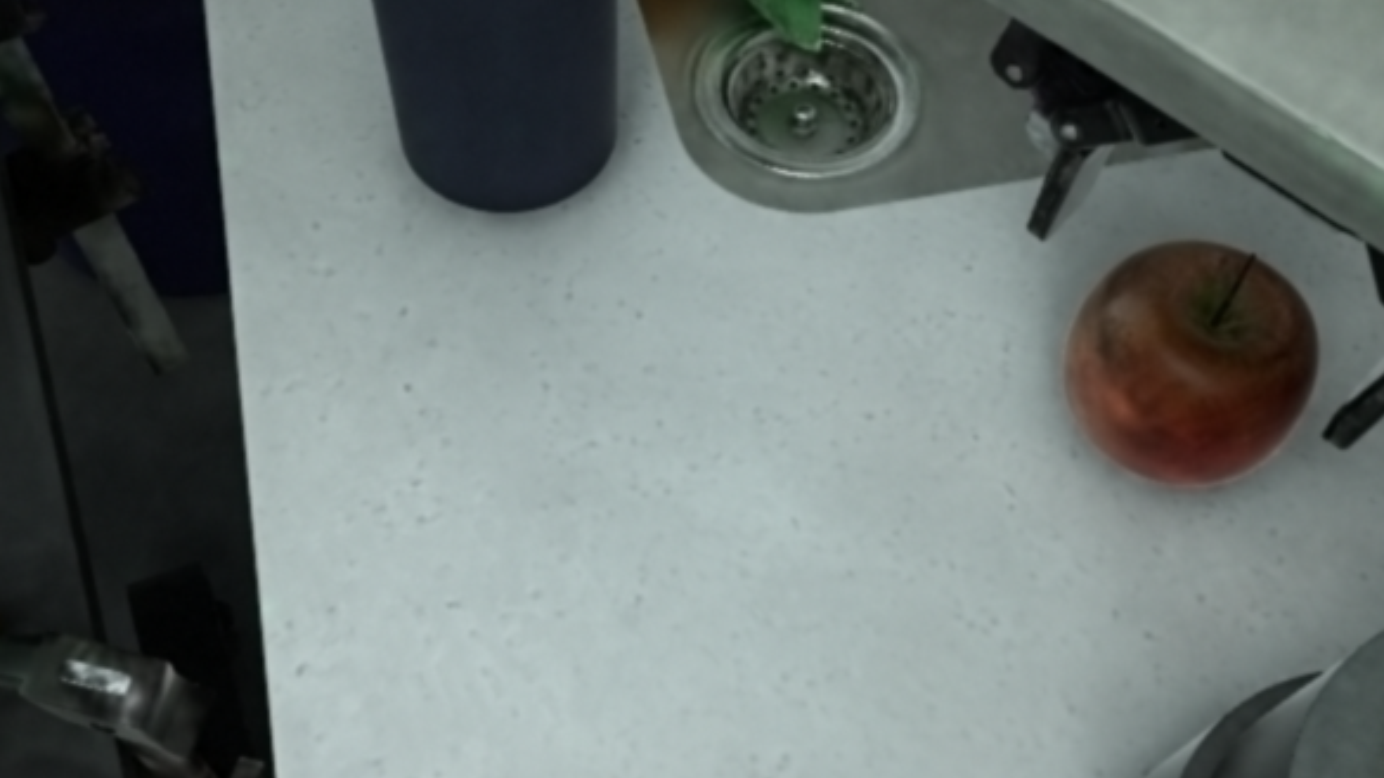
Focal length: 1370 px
Planning a pinch grasp: is the red apple near column 1212, row 381 narrower than the 5 inches finger gap?
A: Yes
B: No
A
What distance is the red apple near column 1212, row 381 from the camera at?
A: 21.8 inches
B: 14.0 inches
B
